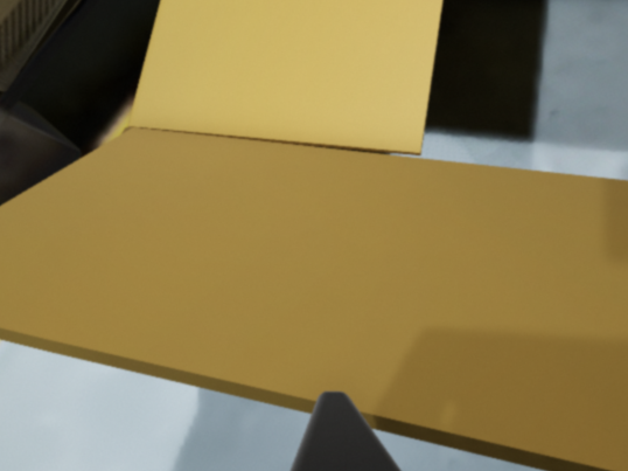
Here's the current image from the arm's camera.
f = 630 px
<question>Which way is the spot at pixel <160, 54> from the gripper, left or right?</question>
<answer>left</answer>
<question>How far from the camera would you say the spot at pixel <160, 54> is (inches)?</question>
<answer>11.8 in</answer>
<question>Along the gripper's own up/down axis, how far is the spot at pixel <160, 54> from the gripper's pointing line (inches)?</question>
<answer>1.0 in up</answer>
